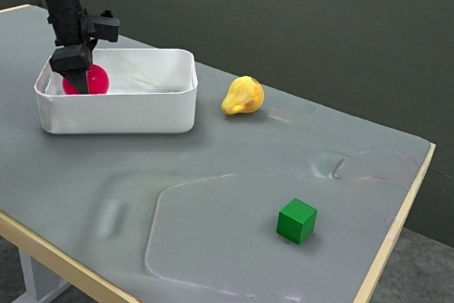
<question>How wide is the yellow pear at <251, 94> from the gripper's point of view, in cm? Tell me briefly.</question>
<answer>Somewhere near 7.5 cm.</answer>
